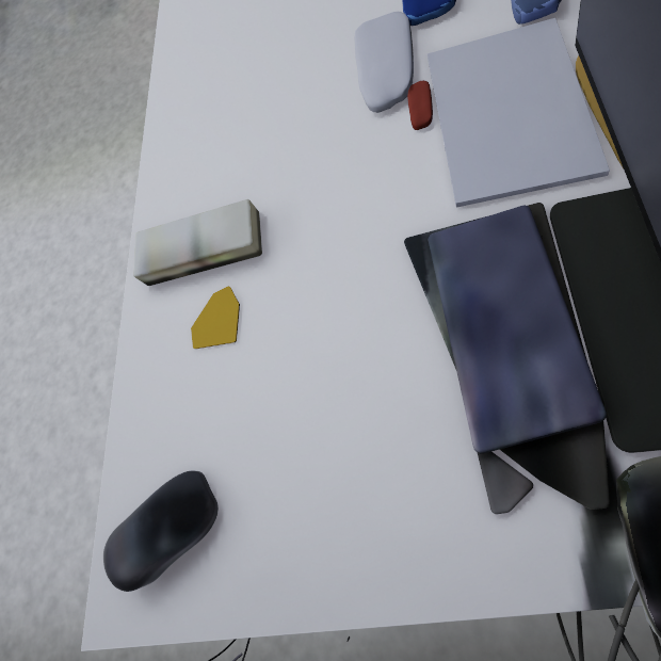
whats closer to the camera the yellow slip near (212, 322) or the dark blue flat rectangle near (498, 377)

The dark blue flat rectangle, by the look of it.

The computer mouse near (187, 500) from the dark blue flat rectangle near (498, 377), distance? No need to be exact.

About 0.29 metres apart.

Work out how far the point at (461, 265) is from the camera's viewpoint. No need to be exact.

Roughly 0.44 metres from the viewpoint.

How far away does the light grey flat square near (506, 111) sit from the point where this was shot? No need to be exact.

The camera is 0.50 metres from the light grey flat square near (506, 111).

